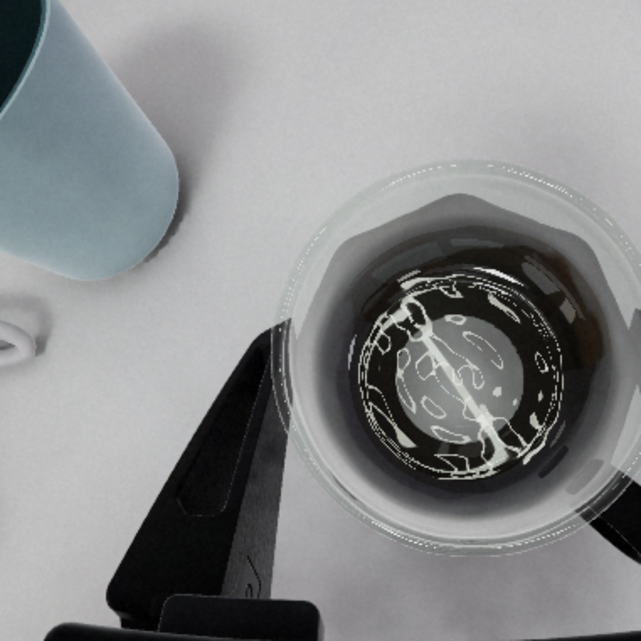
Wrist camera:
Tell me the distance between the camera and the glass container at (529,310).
14.7 centimetres from the camera.

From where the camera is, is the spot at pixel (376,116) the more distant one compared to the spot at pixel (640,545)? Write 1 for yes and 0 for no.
1

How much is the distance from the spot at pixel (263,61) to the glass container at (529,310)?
Straight line: 15.4 centimetres.

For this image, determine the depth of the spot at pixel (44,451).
It's roughly 21.1 centimetres from the lens.

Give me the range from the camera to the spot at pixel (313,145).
21.7 centimetres or so.

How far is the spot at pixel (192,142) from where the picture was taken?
It's 22.6 centimetres away.

